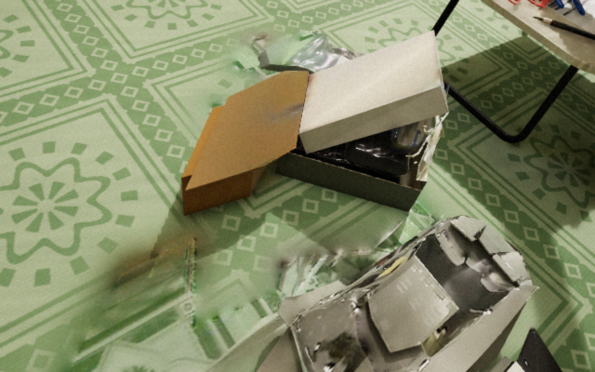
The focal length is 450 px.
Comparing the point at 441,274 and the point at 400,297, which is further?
the point at 441,274

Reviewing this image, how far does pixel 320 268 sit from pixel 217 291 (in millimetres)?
154

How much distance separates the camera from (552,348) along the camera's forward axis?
645mm

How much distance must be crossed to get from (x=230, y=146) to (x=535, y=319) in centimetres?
52.4

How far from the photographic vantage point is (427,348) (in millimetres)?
561

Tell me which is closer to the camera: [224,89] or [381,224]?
[381,224]

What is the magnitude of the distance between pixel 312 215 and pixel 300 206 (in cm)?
2.4

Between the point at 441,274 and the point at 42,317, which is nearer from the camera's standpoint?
the point at 42,317

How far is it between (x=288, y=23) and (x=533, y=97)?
583 millimetres

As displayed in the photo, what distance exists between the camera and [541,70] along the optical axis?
1087mm

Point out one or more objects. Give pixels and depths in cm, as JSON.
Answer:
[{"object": "model kit box", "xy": [331, 103], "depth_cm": 69.7}, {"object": "black hobby knife", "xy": [566, 27], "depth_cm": 73.8}]

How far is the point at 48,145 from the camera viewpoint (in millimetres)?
716

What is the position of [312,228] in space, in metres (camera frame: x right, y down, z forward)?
(0.024, 0.067, 0.703)

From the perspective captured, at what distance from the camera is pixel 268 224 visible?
69.4 cm

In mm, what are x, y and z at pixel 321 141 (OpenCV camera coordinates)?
(37, -69, 697)

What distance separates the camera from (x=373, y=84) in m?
0.683

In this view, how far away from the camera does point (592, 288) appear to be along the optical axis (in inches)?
28.35

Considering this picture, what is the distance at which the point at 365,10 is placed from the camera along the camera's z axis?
1.121 meters
